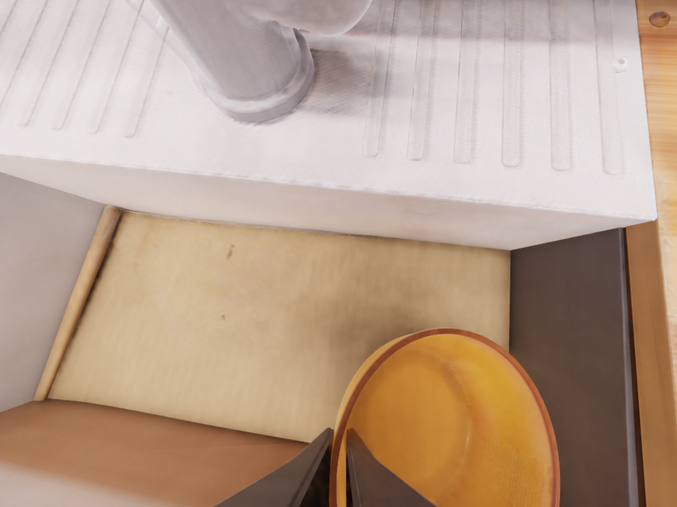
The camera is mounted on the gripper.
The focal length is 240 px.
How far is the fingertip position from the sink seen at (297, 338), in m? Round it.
0.10 metres
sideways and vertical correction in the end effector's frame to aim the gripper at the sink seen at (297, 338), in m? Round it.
0.03 metres left; 0.02 metres down
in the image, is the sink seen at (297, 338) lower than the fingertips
no
